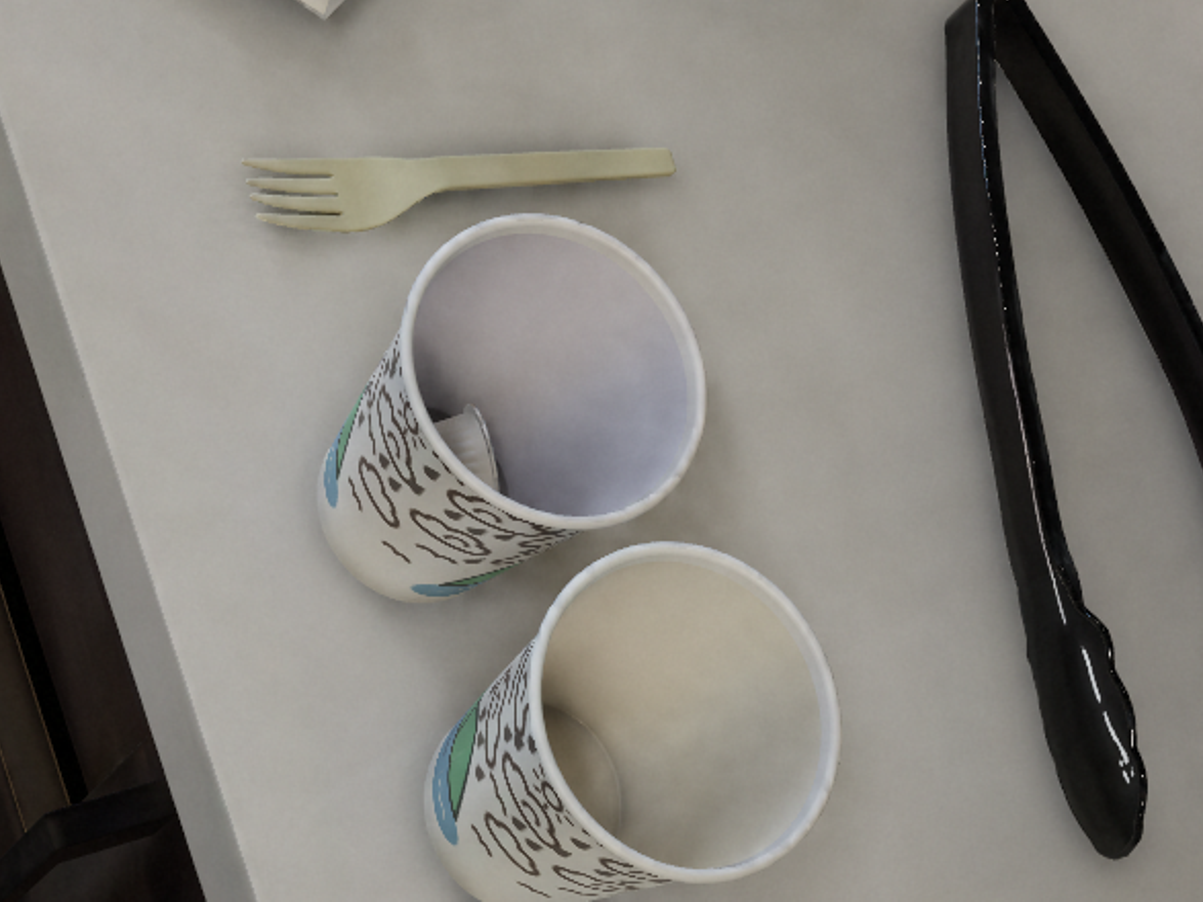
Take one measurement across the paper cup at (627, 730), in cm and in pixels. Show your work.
Physical span ≈ 8.5 cm
Edges: (604, 557), (649, 887)
Apparent span = √((649 − 604)² + (887 − 557)²) = 333 px
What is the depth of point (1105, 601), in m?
0.98
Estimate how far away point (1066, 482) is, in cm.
99.3
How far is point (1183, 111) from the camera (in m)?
1.08
